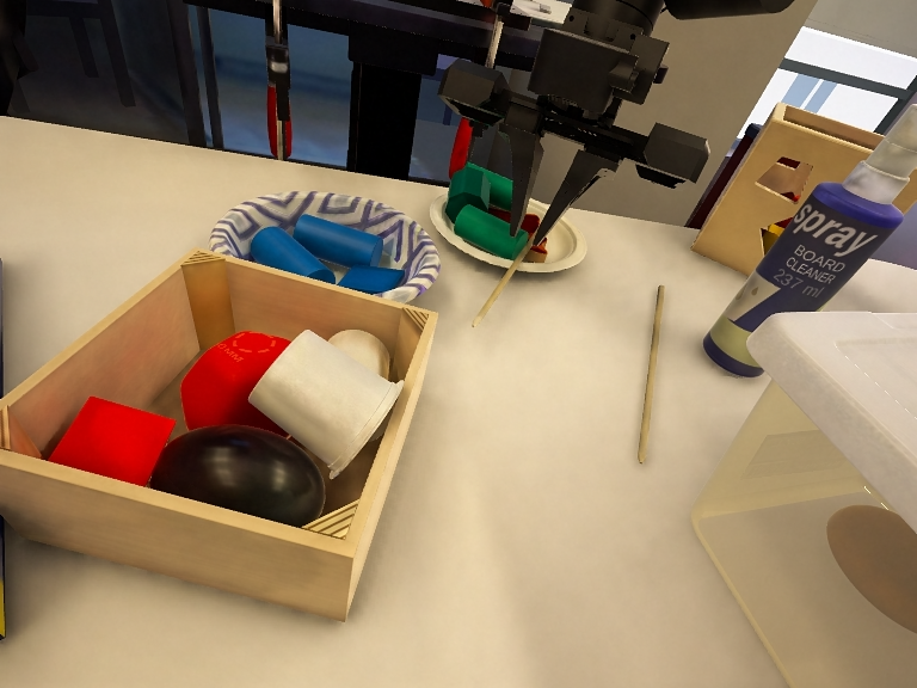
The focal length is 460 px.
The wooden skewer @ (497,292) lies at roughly 33.6 centimeters from the camera.
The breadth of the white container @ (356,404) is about 4.5 centimeters.
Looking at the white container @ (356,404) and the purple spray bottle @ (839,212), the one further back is the purple spray bottle.
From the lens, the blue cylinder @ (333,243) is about 33.3 centimeters away.
